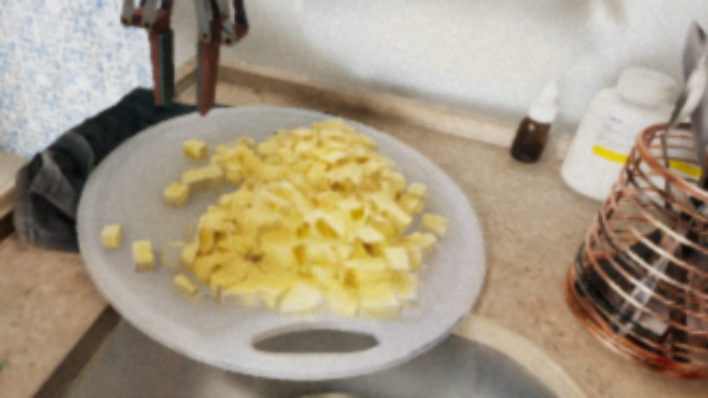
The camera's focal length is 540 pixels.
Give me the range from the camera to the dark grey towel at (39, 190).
0.380 metres
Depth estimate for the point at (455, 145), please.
0.595 metres
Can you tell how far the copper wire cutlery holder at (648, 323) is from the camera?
0.414 metres
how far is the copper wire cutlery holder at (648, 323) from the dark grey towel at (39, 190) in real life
0.446 metres
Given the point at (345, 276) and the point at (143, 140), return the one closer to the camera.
the point at (345, 276)
